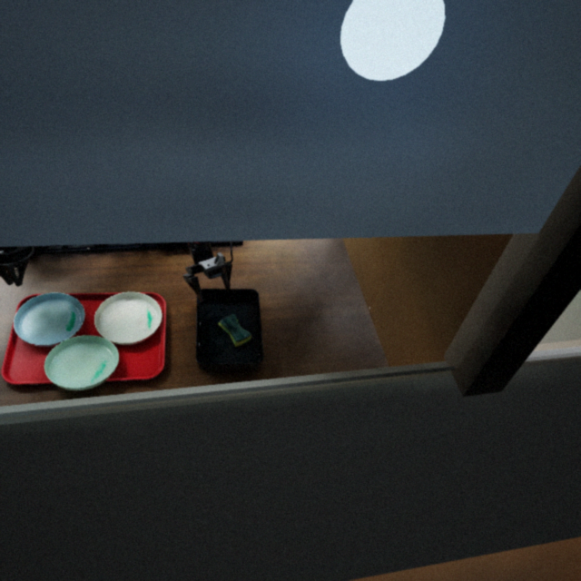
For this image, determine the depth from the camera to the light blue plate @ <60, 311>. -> 5.2 feet
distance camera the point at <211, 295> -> 5.5 feet
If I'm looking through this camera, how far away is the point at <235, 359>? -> 5.1 feet
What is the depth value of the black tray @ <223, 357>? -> 5.1 feet
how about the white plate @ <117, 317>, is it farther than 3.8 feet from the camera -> yes
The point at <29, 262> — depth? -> 5.6 feet
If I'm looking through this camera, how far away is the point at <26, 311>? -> 5.2 feet
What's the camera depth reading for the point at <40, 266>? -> 5.6 feet
